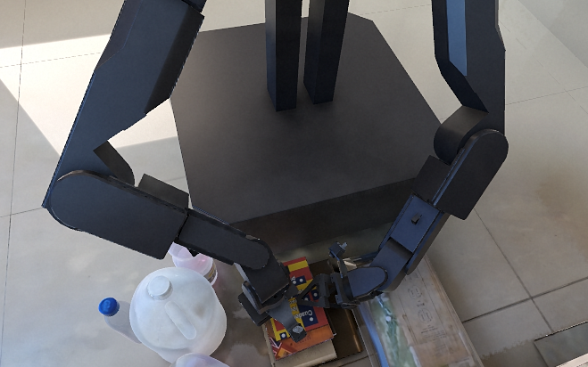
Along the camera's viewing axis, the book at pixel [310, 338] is 80 cm out.
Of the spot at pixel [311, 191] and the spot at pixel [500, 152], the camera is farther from the spot at pixel [311, 191].
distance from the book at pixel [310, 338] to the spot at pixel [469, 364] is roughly 36 cm
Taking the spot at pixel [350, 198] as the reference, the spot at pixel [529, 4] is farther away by 87 cm.
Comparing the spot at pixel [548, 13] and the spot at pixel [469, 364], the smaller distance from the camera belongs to the spot at pixel [469, 364].
